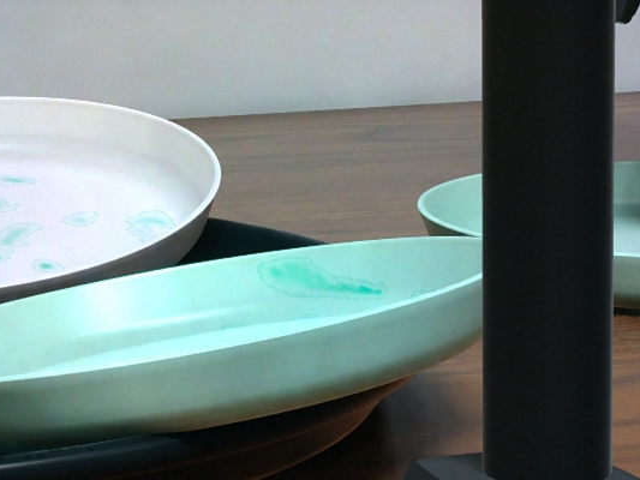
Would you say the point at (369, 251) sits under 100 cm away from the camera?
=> Yes.
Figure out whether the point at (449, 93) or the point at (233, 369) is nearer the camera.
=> point at (233, 369)
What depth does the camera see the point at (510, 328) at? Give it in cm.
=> 49.4
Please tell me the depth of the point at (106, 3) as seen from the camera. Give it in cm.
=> 127.5
